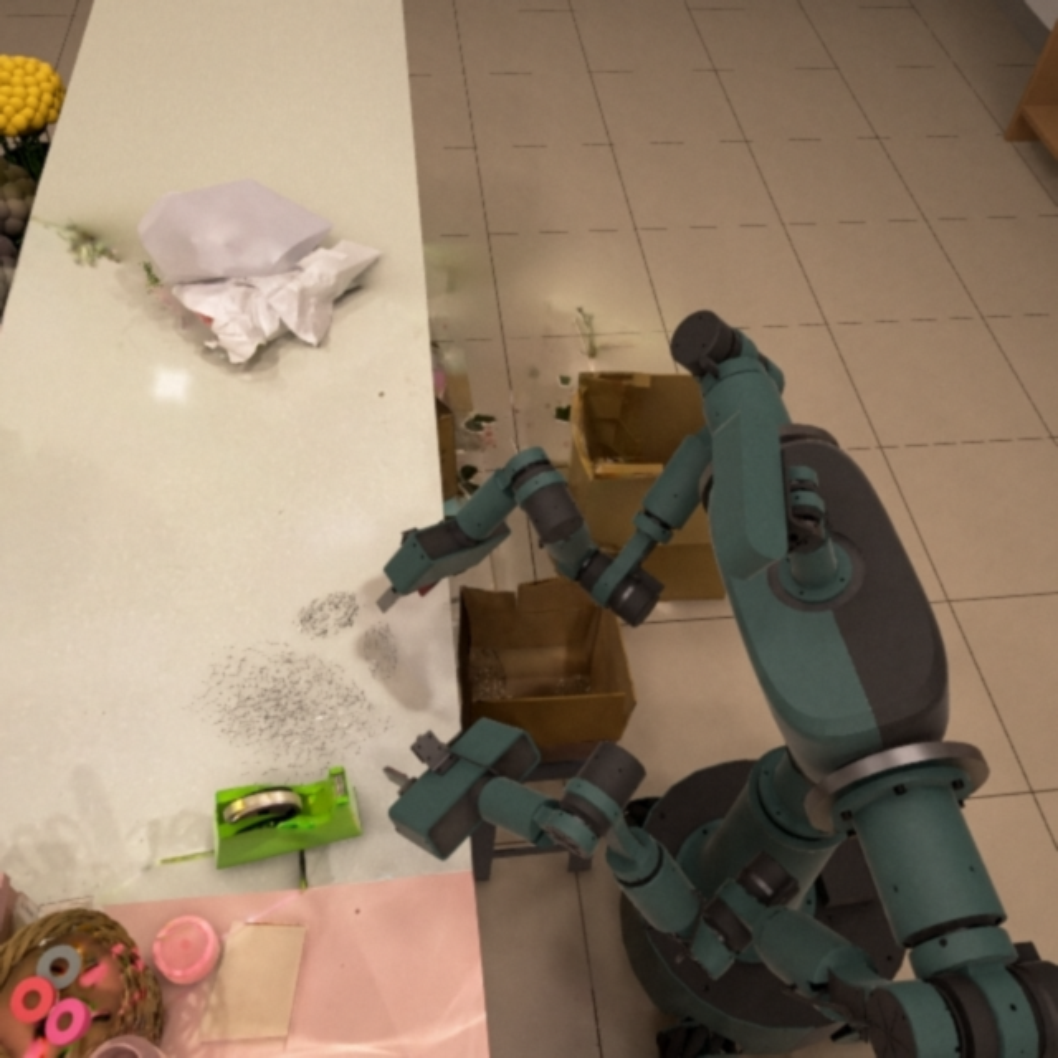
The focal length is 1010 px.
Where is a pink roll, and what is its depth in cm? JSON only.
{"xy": [190, 957], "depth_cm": 107.4}
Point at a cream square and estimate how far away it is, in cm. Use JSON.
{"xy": [275, 962], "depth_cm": 109.6}
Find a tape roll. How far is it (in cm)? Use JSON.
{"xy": [253, 805], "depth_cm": 110.2}
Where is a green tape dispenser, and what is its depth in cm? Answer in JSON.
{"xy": [247, 840], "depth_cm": 111.8}
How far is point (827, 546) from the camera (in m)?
0.911
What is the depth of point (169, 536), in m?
1.444
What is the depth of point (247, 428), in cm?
157.8
